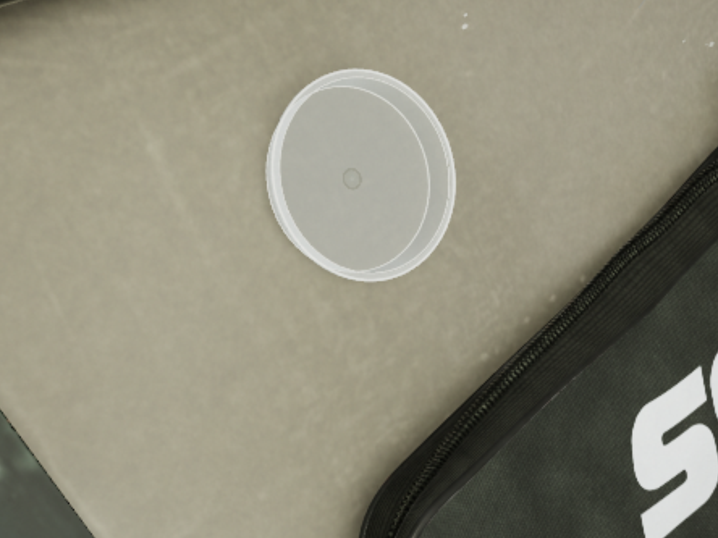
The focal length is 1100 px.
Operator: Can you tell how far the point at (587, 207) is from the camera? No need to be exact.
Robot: The scene depth at the point at (587, 207) is 16 inches.
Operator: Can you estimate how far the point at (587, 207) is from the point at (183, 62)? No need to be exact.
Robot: A string stretched from the point at (183, 62) to the point at (587, 207) would measure 6 inches.
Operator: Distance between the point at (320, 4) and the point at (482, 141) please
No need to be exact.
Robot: The point at (320, 4) and the point at (482, 141) sit about 3 inches from each other.
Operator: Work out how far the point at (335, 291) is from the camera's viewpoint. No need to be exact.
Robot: The distance between the lens and the point at (335, 291) is 14 inches.
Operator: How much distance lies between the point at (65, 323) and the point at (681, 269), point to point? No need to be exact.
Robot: In the real scene, the point at (65, 323) and the point at (681, 269) are separated by 9 inches, point to point.
